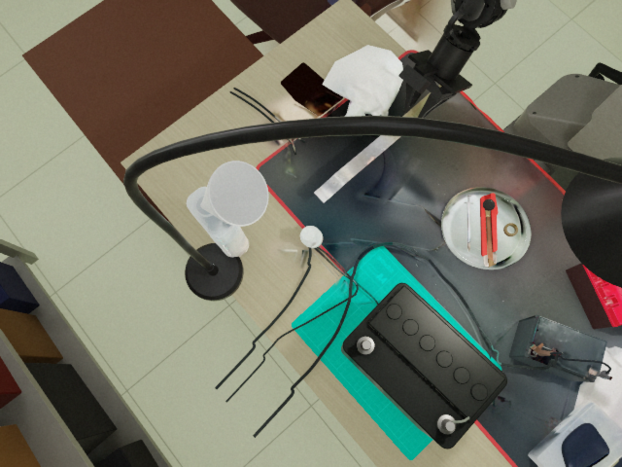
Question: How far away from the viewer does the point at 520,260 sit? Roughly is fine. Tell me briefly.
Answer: Somewhere near 92 centimetres.

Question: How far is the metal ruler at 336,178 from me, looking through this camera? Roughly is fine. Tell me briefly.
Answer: 91 centimetres from the camera.

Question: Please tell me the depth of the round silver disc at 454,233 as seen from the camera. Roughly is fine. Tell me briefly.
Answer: Around 94 centimetres.

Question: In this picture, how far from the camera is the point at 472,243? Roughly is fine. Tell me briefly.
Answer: About 93 centimetres.

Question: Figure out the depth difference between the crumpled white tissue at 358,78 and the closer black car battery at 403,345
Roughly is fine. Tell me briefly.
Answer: About 32 centimetres further away.

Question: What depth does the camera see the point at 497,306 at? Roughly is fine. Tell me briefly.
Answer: Somewhere near 90 centimetres.

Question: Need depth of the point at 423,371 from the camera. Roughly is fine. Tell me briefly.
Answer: About 69 centimetres from the camera.

